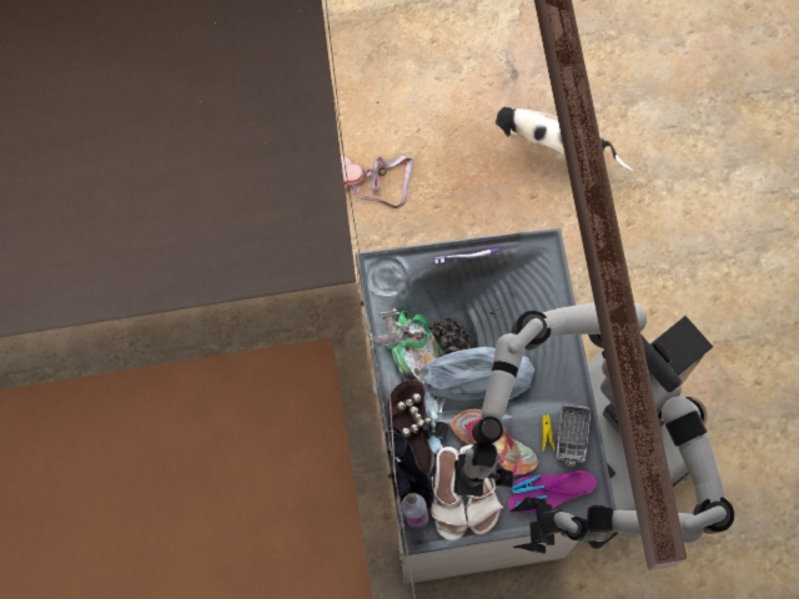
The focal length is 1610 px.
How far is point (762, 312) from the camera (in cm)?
547.6
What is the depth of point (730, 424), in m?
5.373
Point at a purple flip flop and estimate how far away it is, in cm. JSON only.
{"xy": [586, 484], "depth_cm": 429.9}
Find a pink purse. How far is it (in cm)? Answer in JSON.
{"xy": [351, 170], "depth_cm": 561.0}
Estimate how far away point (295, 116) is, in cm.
405.8
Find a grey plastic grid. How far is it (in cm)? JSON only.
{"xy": [571, 439], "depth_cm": 432.9}
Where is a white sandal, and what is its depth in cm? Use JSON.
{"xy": [441, 509], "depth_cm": 427.2}
